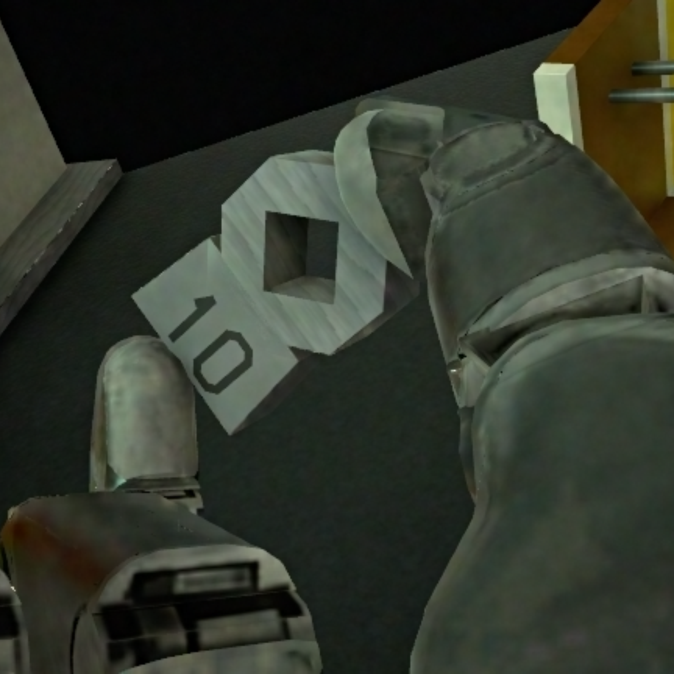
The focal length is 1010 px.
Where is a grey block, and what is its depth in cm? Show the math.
Pixel: (234, 356)
Edge pixels: (221, 219), (330, 355)
Apparent size = sqrt((330 - 221)**2 + (355 - 219)**2) = 174 px
Actual size ~ 2.4 cm
Depth = focal length * actual size / apparent size = 1010 * 2.4 / 174 = 13.9 cm
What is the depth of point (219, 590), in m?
0.07
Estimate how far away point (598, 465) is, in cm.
6.0
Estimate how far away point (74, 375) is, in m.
0.31
